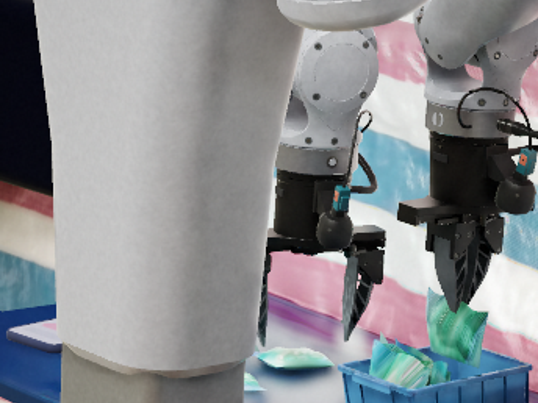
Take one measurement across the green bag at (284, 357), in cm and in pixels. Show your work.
Actual size ≈ 6.8 cm
Endpoints: (256, 356), (331, 361)
Apparent size = √((331 - 256)² + (361 - 356)²) = 75 px
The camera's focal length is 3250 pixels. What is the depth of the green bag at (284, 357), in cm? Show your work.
Depth = focal length × actual size / apparent size = 3250 × 6.8 / 75 = 294.7 cm
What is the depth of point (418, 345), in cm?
305.6
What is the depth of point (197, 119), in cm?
238.2
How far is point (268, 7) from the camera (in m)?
2.373
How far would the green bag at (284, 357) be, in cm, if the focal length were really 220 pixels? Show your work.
Depth = focal length × actual size / apparent size = 220 × 6.8 / 75 = 19.9 cm
